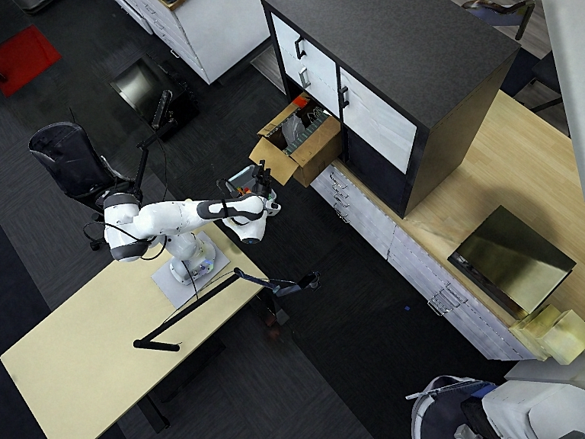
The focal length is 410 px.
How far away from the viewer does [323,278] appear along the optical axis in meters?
2.69

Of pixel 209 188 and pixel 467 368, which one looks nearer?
pixel 467 368

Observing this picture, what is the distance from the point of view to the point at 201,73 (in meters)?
3.19

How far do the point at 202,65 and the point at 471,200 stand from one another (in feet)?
7.17

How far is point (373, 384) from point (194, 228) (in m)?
1.64

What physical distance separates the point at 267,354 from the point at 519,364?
4.749 feet

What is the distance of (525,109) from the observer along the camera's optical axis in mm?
1976

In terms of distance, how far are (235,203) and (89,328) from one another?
1073 millimetres

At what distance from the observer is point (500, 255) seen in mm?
1596

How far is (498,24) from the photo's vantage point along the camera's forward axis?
2.44 meters

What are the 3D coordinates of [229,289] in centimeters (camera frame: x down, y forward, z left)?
(31.9, 189.3, 28.7)

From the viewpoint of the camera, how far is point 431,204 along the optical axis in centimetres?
188.3

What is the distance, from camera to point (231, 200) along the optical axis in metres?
1.40

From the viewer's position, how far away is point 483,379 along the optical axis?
7.763 ft

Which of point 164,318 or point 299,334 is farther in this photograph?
point 299,334

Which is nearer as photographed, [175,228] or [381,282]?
[175,228]

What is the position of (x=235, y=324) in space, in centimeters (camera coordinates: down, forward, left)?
(67.6, 267.4, 36.7)
